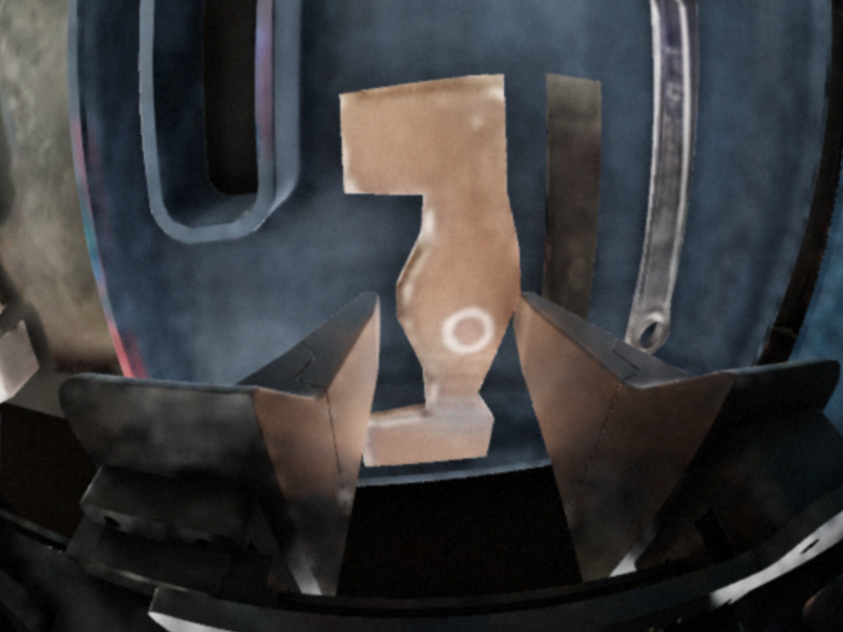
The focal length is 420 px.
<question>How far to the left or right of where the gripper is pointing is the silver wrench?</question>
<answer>Right by 85 millimeters</answer>
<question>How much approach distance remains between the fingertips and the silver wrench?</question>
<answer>About 33 millimeters</answer>
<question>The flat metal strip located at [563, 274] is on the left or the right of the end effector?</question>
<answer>Right</answer>
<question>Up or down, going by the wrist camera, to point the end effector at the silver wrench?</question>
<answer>Up</answer>
